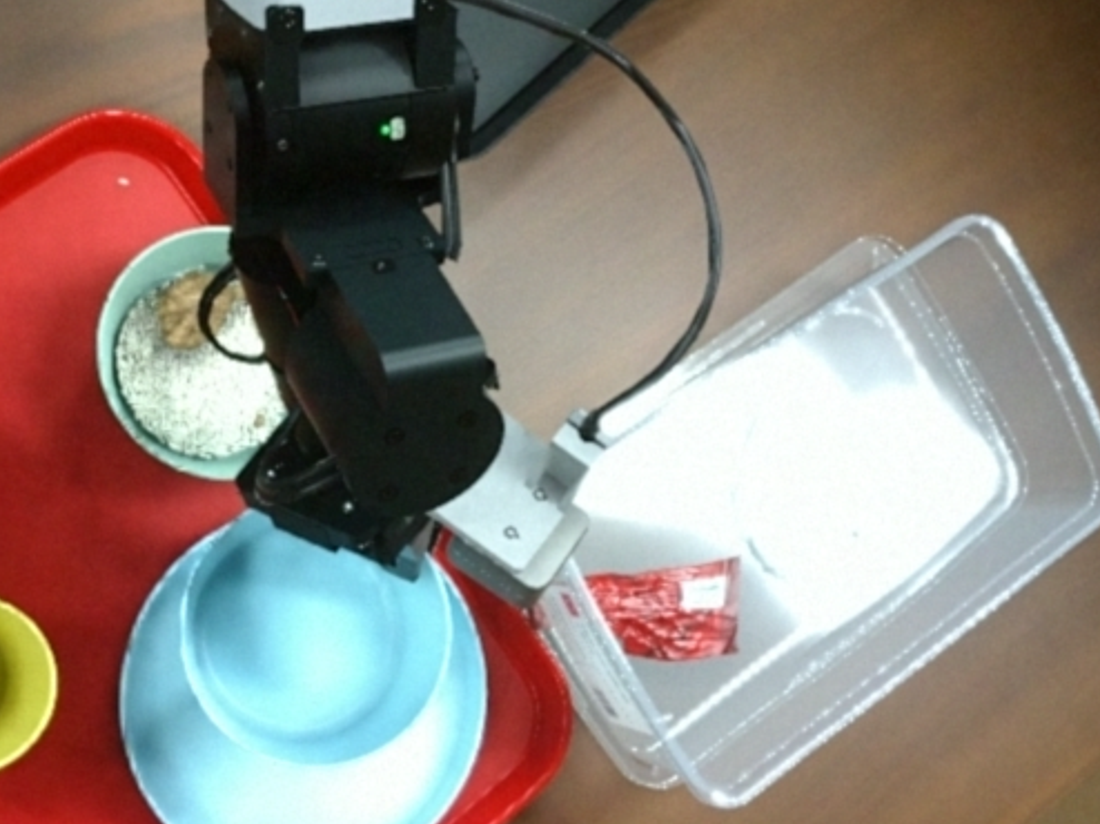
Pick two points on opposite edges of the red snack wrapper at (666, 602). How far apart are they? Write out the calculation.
Physical span ≈ 5.0 cm
Opposite edges: (662, 570), (674, 661)
Apparent span = √((674 − 662)² + (661 − 570)²) = 92 px
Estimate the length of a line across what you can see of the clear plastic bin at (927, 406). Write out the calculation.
Physical span ≈ 32.8 cm
Opposite edges: (586, 692), (1057, 325)
Apparent span = √((1057 − 586)² + (692 − 325)²) = 597 px
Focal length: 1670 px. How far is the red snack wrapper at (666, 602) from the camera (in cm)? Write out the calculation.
Depth = focal length × physical span ÷ apparent span = 1670 × 5.0 ÷ 92 = 90.8 cm
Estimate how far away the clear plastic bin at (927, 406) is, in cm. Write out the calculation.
Depth = focal length × physical span ÷ apparent span = 1670 × 32.8 ÷ 597 = 91.8 cm
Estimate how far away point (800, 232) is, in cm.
97.4
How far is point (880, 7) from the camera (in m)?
1.004
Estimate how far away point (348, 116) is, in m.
0.533
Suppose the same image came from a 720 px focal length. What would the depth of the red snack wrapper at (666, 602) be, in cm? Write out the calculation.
Depth = focal length × physical span ÷ apparent span = 720 × 5.0 ÷ 92 = 39.1 cm
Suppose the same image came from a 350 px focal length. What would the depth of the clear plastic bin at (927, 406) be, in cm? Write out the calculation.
Depth = focal length × physical span ÷ apparent span = 350 × 32.8 ÷ 597 = 19.2 cm
